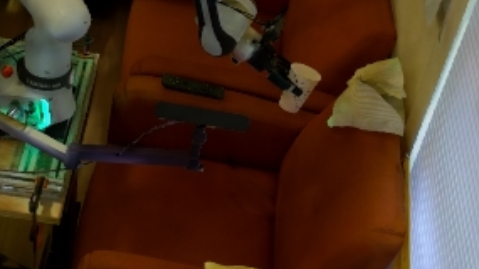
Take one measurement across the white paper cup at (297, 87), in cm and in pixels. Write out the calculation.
True size ≈ 13.3 cm
Edge pixels: (286, 110), (308, 67)
Size in the image = √((308 - 286)² + (110 - 67)²) = 48 px
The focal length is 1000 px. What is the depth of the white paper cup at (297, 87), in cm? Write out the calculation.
Depth = focal length × true size / size in the image = 1000 × 13.3 / 48 = 277.1 cm
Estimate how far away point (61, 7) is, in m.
2.158
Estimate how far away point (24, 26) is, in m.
3.963
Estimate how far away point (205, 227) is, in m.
2.721
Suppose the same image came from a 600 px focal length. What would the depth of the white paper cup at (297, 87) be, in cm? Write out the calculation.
Depth = focal length × true size / size in the image = 600 × 13.3 / 48 = 166.2 cm
